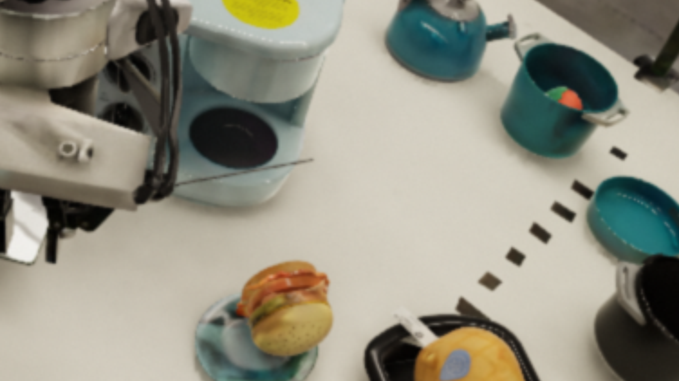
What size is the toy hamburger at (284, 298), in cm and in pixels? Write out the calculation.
Real size ≈ 7.5 cm
Edges: (267, 269), (313, 348)
Size in the image = √((313 − 267)² + (348 − 269)²) = 91 px
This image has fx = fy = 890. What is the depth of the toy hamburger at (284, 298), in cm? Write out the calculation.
Depth = focal length × real size ÷ size in the image = 890 × 7.5 ÷ 91 = 73.4 cm
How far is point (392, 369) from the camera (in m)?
0.778
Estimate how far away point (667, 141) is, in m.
1.091
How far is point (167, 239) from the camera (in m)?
0.811
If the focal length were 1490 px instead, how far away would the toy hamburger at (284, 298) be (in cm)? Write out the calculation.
Depth = focal length × real size ÷ size in the image = 1490 × 7.5 ÷ 91 = 122.8 cm
